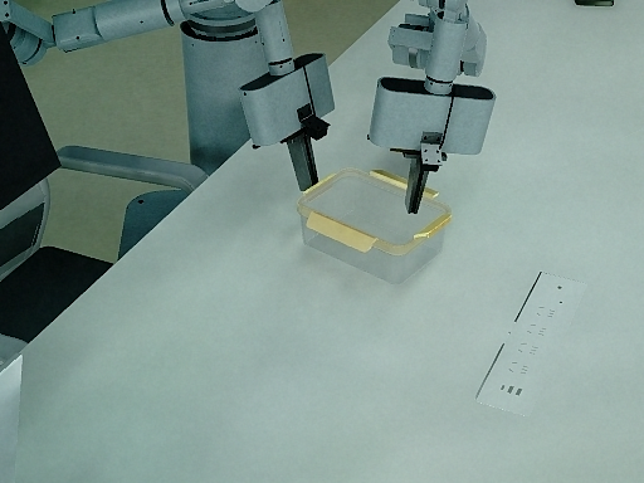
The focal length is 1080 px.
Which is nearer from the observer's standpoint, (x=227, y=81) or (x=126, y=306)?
(x=126, y=306)

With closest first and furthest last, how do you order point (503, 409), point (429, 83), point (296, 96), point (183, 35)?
1. point (503, 409)
2. point (429, 83)
3. point (296, 96)
4. point (183, 35)

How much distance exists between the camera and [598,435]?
1.263 meters

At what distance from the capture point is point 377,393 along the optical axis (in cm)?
132.8

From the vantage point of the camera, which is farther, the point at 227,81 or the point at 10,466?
the point at 227,81

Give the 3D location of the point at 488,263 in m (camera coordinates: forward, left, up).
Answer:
(1.551, -0.238, -0.031)

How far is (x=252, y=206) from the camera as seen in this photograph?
1683 mm

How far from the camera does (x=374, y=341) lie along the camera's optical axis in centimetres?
140.9

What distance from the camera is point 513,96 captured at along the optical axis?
1987mm

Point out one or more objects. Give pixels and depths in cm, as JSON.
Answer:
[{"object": "clear storage box", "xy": [340, 214], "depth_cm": 152.2}]

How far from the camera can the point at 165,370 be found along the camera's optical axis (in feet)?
4.483

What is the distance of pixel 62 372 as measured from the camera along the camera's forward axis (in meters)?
1.365

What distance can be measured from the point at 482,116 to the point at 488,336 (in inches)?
11.44

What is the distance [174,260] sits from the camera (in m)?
1.564

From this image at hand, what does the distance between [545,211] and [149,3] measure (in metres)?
0.669

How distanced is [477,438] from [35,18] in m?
0.799

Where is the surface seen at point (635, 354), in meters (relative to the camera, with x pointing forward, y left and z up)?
(1.383, -0.400, -0.144)

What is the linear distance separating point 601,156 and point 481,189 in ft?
0.771
